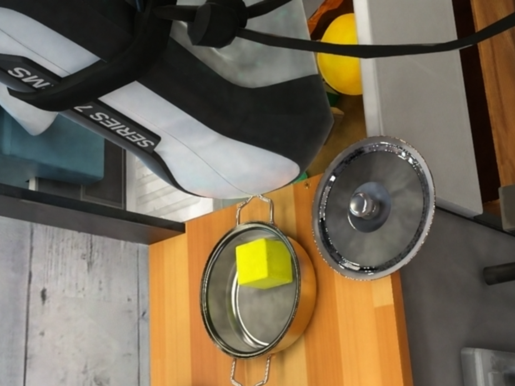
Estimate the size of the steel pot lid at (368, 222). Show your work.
Real span ~ 10.1 cm
Edge pixels: (350, 278), (397, 137)
Span in the image = sqrt((397 - 350)**2 + (278 - 137)**2) = 149 px
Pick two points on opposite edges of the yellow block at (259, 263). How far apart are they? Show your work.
Real span ~ 4.0 cm
Edge pixels: (237, 265), (291, 261)
Span in the image = sqrt((291 - 237)**2 + (265 - 261)**2) = 54 px
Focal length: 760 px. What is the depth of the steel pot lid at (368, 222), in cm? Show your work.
Distance from the camera = focal length * real span / span in the image = 760 * 10.1 / 149 = 51.5 cm
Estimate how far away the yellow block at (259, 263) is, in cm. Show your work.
Distance from the camera = focal length * real span / span in the image = 760 * 4.0 / 54 = 56.3 cm
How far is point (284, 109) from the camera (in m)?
0.354
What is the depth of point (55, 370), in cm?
59.0
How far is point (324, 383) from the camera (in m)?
0.525
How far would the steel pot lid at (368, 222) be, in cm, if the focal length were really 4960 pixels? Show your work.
Distance from the camera = focal length * real span / span in the image = 4960 * 10.1 / 149 = 336.2 cm
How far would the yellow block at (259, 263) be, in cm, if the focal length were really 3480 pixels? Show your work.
Distance from the camera = focal length * real span / span in the image = 3480 * 4.0 / 54 = 257.8 cm
